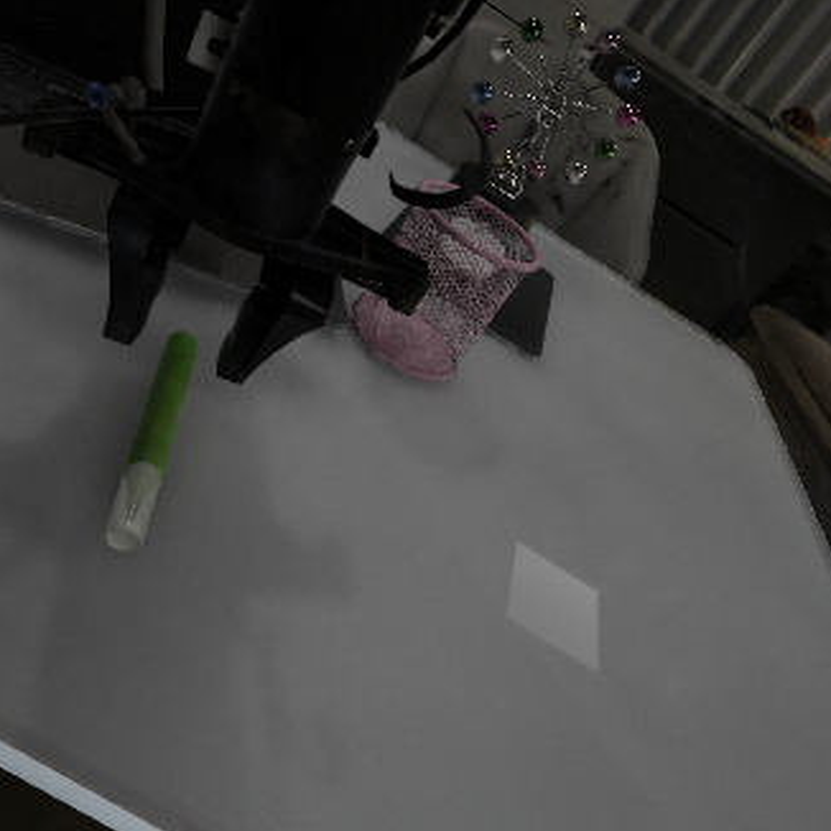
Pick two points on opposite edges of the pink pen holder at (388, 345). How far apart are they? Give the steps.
Actual span ~ 12.4 cm
Opposite edges: (380, 356), (498, 209)
Span in the image = sqrt((498 - 380)**2 + (356 - 209)**2) = 189 px
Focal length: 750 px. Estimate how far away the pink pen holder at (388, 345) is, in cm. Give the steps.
Depth = focal length * actual span / span in the image = 750 * 12.4 / 189 = 49.2 cm
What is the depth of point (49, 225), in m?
0.385
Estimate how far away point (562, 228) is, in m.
1.023
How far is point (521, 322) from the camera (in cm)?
61.7
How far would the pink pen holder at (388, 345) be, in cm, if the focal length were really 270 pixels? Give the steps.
Depth = focal length * actual span / span in the image = 270 * 12.4 / 189 = 17.7 cm
